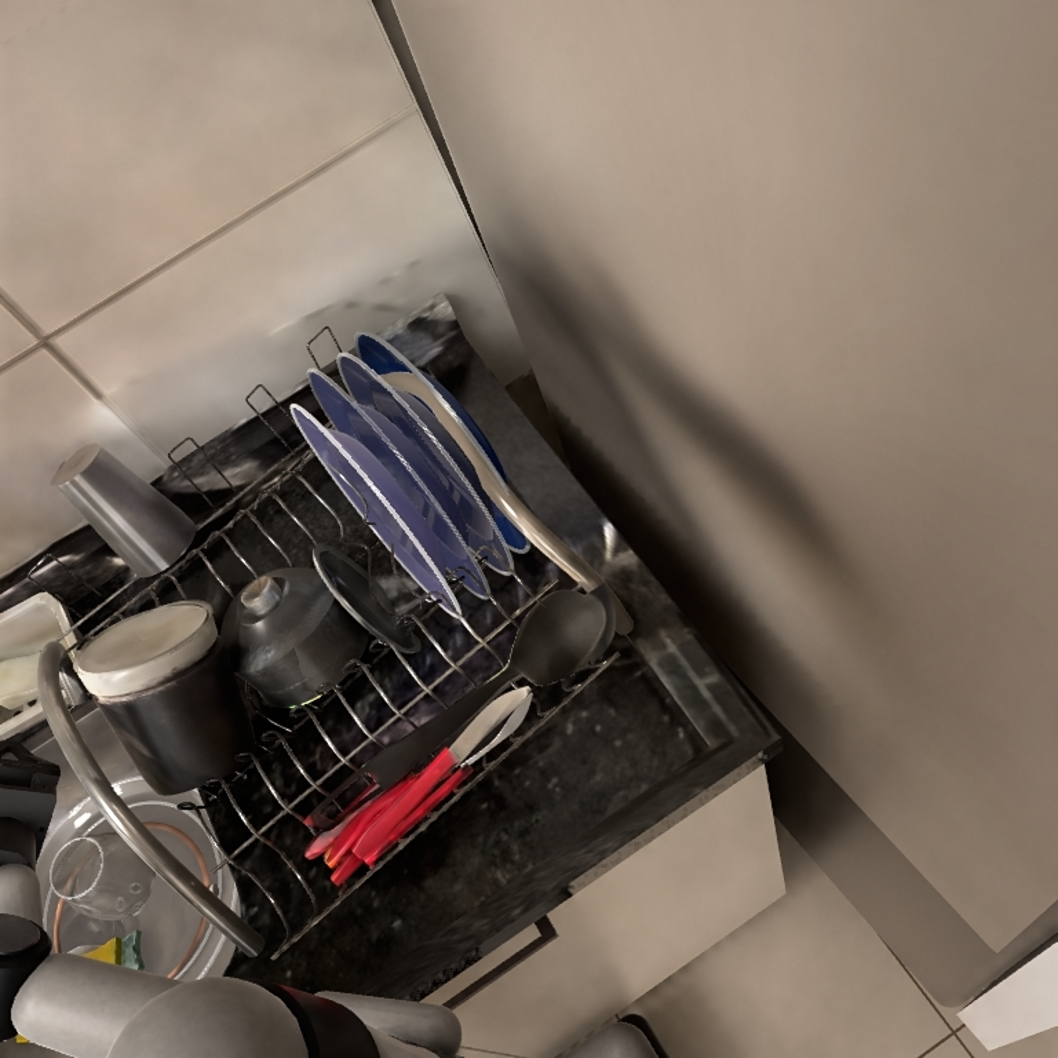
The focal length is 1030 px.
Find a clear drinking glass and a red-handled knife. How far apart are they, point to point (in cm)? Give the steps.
Clear drinking glass: pixel (79, 879), depth ≈ 98.5 cm
Red-handled knife: pixel (499, 704), depth ≈ 83.7 cm
Offset in the image plane ≈ 44.8 cm
Depth offset = 98.5 − 83.7 = 14.8 cm
Straight-line distance = √(offset in the image plane² + depth offset²) = √(44.8² + 14.8²) = 47.2 cm
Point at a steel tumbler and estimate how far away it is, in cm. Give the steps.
Location: (91, 469)
Edges: (71, 454), (176, 559)
Apparent size = √((176 − 71)² + (559 − 454)²) = 148 px
Real size ≈ 13.2 cm
Distance from the camera = focal length × real size / apparent size = 1030 × 13.2 / 148 = 91.9 cm
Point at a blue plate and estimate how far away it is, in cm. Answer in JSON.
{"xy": [407, 537], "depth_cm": 95.9}
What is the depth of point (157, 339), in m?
0.937
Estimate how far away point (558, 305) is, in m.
0.847
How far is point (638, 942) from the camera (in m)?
1.229
